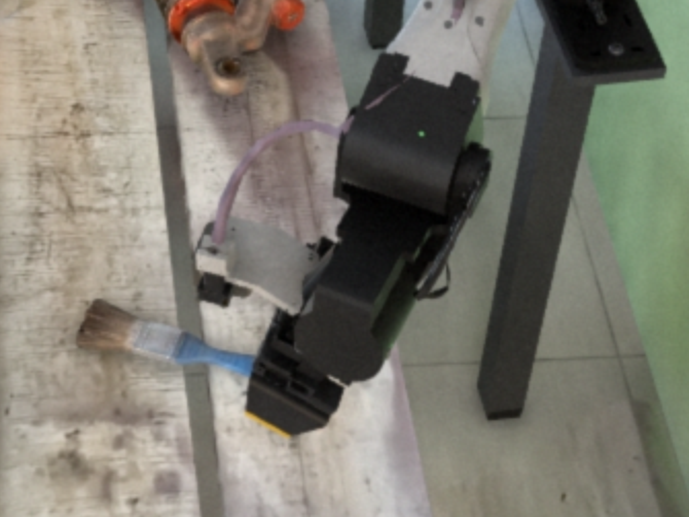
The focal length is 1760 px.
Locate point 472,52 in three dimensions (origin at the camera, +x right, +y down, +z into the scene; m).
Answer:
(0.074, -0.120, 1.034)

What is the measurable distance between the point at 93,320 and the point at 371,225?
0.285m

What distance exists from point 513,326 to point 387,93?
831 mm

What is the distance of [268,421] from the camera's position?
1168mm

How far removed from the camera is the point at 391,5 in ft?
7.542

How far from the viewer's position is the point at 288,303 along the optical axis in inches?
44.59

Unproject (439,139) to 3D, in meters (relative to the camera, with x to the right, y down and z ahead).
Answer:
(0.054, -0.069, 1.017)

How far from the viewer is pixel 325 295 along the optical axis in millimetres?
1010

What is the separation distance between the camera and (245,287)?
1.153 meters

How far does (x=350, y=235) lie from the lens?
103.8 cm

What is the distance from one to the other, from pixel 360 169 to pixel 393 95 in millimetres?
47

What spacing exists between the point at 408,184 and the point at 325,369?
12.2 centimetres

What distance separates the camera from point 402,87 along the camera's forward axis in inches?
40.57

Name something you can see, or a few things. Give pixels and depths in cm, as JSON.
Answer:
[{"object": "grey shock absorber", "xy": [216, 31], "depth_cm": 140.1}, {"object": "blue handled paint brush", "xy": [126, 336], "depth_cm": 123.9}]

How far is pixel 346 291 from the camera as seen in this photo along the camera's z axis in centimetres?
100.7
